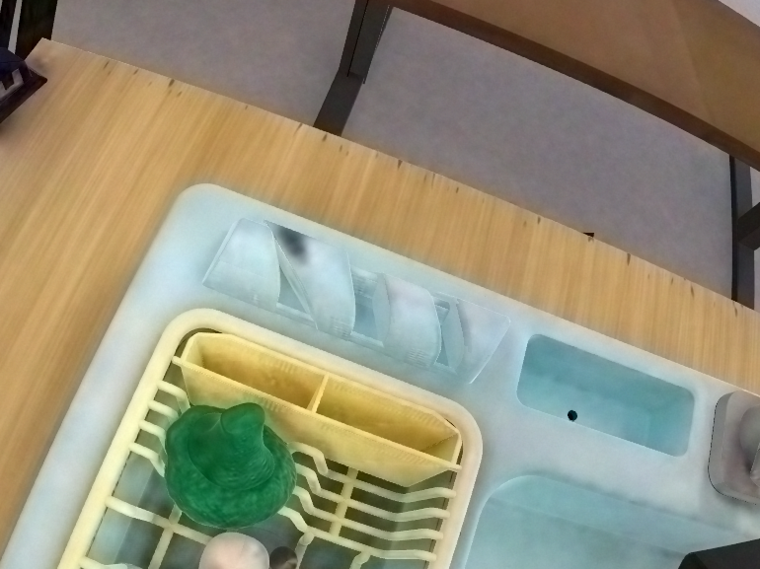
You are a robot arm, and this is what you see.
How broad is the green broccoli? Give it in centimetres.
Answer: 4.8
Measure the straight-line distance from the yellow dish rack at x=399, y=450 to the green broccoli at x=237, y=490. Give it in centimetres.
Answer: 6.3
